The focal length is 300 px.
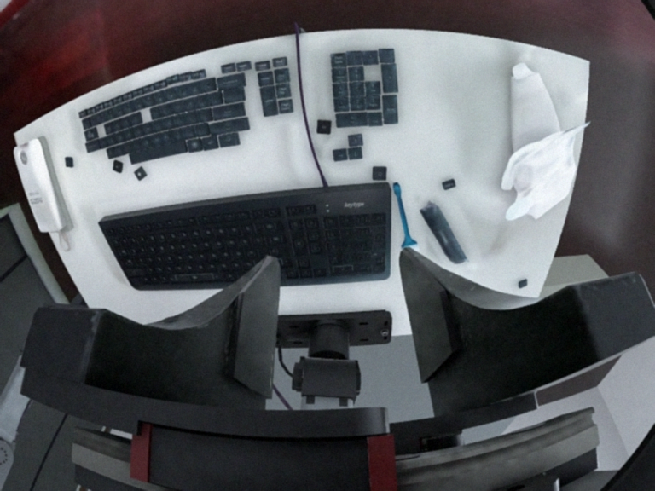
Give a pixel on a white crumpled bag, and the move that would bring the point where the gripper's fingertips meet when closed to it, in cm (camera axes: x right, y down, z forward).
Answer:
[545,180], offset (26.2, -8.2, 15.7)

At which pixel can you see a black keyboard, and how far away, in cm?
(312, 251), 39.7 cm

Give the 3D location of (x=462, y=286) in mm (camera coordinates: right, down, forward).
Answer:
(42, 13, 87)

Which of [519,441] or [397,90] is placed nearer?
[519,441]

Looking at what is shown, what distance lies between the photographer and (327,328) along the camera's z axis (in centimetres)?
44.4

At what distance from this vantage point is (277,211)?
0.365 metres

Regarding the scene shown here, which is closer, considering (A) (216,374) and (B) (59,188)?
(A) (216,374)

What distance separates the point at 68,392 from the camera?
0.093ft

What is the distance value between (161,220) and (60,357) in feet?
1.275

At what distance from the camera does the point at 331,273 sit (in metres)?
0.421

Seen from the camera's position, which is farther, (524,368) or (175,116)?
(175,116)

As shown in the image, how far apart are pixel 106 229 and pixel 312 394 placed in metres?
0.384

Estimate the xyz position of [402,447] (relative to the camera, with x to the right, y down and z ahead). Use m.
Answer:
(0.019, 0.051, 0.064)

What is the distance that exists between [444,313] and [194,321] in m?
0.071

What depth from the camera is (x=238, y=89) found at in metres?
0.290

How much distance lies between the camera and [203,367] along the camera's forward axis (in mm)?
67

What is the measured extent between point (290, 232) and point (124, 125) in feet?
0.860

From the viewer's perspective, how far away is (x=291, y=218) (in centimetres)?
36.5

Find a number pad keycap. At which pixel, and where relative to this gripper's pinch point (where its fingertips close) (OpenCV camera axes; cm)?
(387, 67), offset (5.8, -18.6, 13.1)

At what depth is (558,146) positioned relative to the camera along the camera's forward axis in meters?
0.265

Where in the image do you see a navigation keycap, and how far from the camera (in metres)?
(266, 98), 0.296 metres
